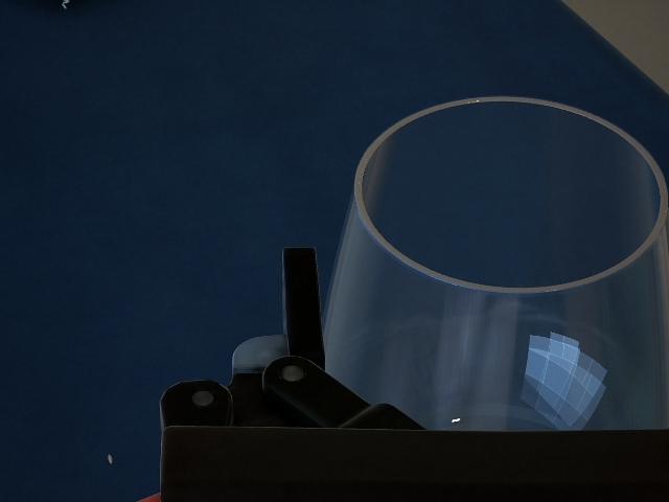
**Tell me if the surface at (4, 89) is beyond 30 cm from the camera. Return JSON.**
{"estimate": true}

**Checking: how far is the surface at (243, 21) from my camera right now in cm? Round it. Return JSON.**
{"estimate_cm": 79}

**If you stretched a string from the surface at (375, 83) straight to the surface at (4, 89), how long would it be in cm? Round it. Return JSON.**
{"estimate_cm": 12}

**how about the surface at (212, 344), is it farther than 100 cm from the camera
Return JSON.**
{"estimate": false}

**Looking at this photo, what's the depth of the surface at (74, 96) in cm? Round it. Return JSON.**
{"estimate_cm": 76}

**Where along the depth axis is the surface at (375, 83), counting from the camera in cm? Round it. Return JSON.**
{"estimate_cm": 76}

**The surface at (243, 21) from the surface at (293, 224), distance in cm? Round it. Return JSON.**
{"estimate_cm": 11}

